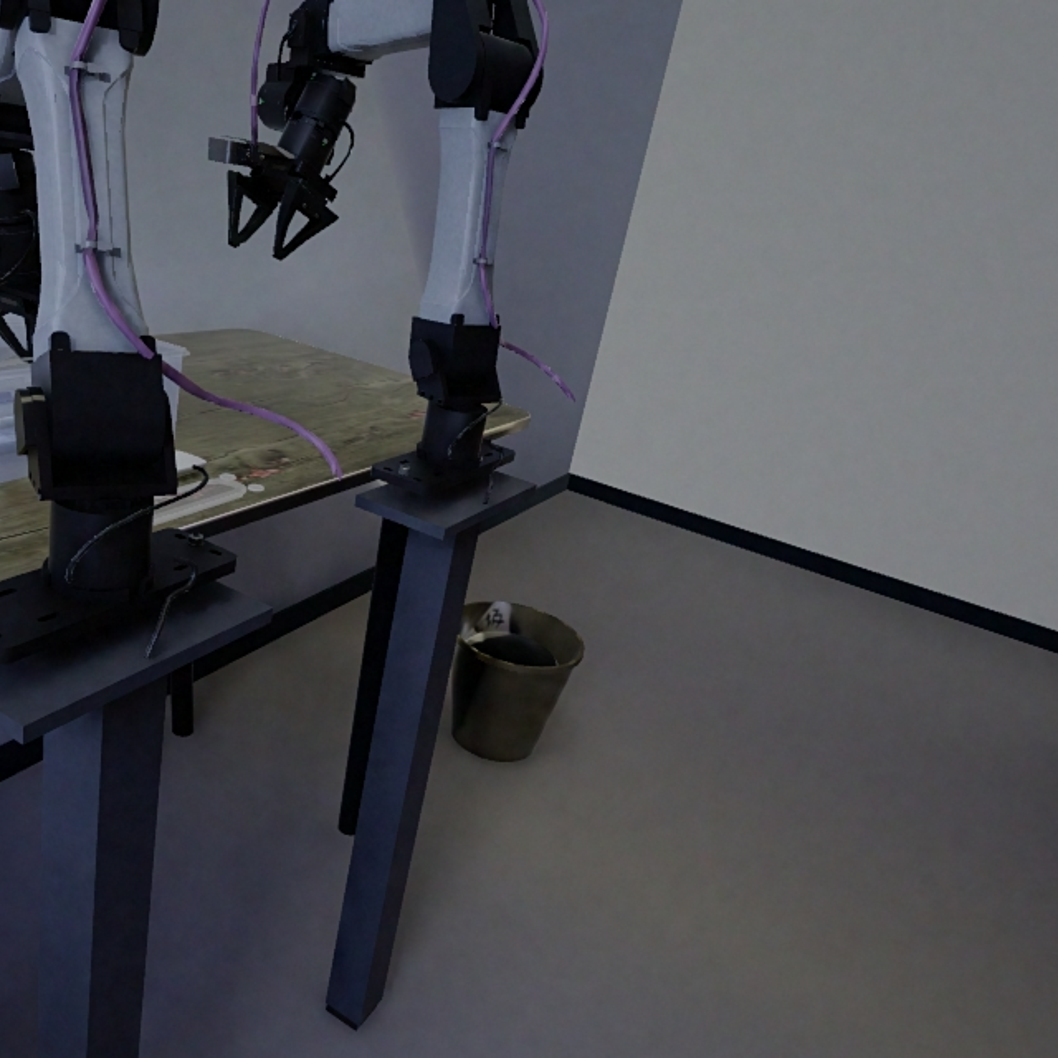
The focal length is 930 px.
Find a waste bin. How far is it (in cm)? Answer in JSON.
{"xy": [509, 695], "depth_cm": 175.0}
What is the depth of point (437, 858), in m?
1.55
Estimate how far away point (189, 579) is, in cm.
62.4
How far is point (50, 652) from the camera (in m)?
0.57
